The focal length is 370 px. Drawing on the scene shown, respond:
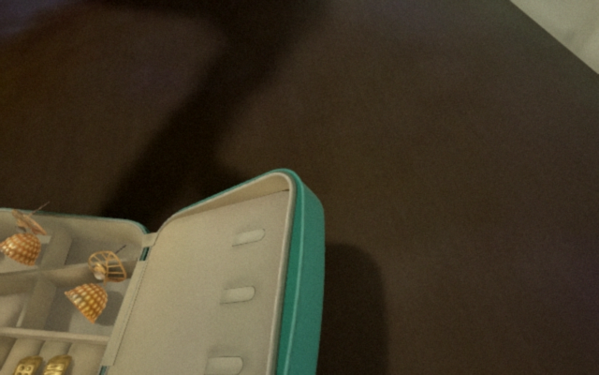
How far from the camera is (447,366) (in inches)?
7.48

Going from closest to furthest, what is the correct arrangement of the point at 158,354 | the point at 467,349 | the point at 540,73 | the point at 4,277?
the point at 158,354 < the point at 4,277 < the point at 467,349 < the point at 540,73

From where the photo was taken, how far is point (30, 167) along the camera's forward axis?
24.4cm

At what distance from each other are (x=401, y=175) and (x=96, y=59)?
27.3 cm

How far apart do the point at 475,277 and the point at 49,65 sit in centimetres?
36.2

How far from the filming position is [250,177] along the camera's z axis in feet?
0.830

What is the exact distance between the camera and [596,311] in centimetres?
21.4

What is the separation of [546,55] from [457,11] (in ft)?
0.346

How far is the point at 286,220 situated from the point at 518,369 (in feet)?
0.518

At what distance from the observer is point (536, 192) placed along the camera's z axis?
26.5 centimetres

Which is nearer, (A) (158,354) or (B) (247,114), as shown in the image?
(A) (158,354)

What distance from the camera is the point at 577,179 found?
0.276 meters

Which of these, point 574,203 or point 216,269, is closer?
point 216,269

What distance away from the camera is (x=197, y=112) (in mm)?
287

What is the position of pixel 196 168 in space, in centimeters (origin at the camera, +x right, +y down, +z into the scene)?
(-7.2, -1.3, 25.4)

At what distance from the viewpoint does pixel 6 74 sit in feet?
0.971

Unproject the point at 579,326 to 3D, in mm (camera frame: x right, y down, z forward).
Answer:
(159, 79, 208)
